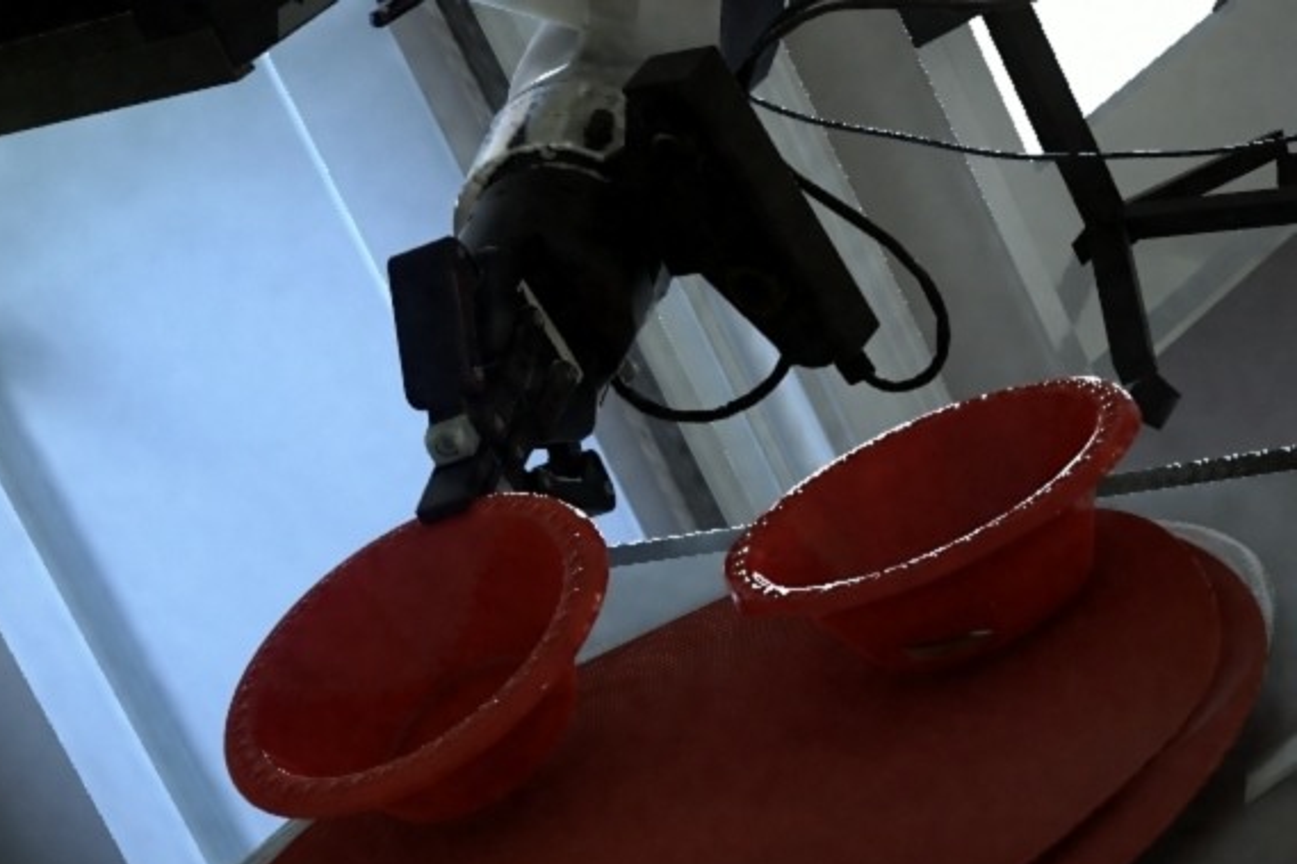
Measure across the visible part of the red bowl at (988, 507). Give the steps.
True span ≈ 12.2 cm
Edge pixels: (789, 615), (1132, 444)
Span in the image = √((1132 − 789)² + (615 − 444)²) = 383 px
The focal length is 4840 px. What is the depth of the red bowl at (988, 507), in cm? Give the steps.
Distance = focal length × true span ÷ span in the image = 4840 × 12.2 ÷ 383 = 154.2 cm
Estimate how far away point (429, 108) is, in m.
3.129
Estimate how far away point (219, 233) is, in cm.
334.2
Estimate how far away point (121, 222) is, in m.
3.400
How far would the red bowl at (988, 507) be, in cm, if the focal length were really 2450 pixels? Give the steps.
Distance = focal length × true span ÷ span in the image = 2450 × 12.2 ÷ 383 = 78.0 cm
